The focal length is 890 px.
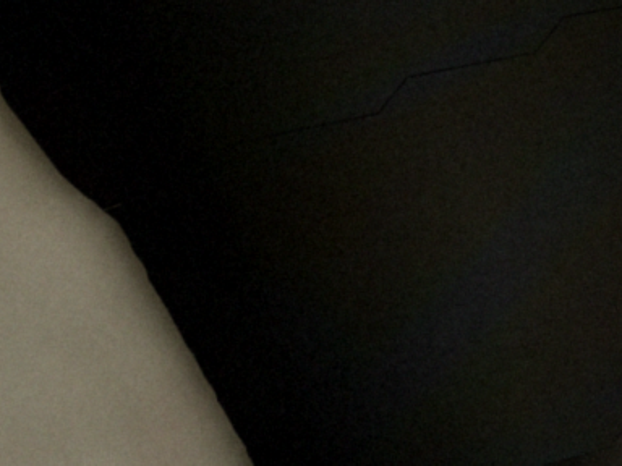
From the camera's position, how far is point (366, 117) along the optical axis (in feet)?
0.69

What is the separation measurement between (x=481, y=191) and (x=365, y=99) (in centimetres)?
3.8

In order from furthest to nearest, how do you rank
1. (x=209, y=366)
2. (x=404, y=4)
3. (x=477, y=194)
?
(x=209, y=366), (x=477, y=194), (x=404, y=4)

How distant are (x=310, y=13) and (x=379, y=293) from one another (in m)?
0.07

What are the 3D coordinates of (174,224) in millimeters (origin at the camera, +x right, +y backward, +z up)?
(-34, -223, 2)

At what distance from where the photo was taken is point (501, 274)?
0.754ft

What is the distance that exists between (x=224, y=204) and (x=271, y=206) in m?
0.01

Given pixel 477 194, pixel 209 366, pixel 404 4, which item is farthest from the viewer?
pixel 209 366

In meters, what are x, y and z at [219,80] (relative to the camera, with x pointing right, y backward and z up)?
(-0.021, -0.205, 0.035)

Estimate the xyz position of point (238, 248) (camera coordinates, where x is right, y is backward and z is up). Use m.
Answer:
(-0.018, -0.226, -0.004)

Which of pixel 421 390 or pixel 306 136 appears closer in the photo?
pixel 306 136

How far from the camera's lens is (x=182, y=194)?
0.22 metres

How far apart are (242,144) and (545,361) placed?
0.10 m

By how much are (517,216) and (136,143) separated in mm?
95

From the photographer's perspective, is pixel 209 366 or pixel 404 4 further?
pixel 209 366

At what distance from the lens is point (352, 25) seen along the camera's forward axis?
20.0 centimetres

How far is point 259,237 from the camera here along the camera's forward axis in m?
0.22

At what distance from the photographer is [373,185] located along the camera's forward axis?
21.7 cm

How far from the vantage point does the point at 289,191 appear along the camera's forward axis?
218 millimetres

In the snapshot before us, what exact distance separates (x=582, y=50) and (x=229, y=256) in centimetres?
9.8

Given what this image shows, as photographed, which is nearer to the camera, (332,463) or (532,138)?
(532,138)

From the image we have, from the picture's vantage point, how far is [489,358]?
9.48 inches

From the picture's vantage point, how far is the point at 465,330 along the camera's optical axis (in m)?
0.24
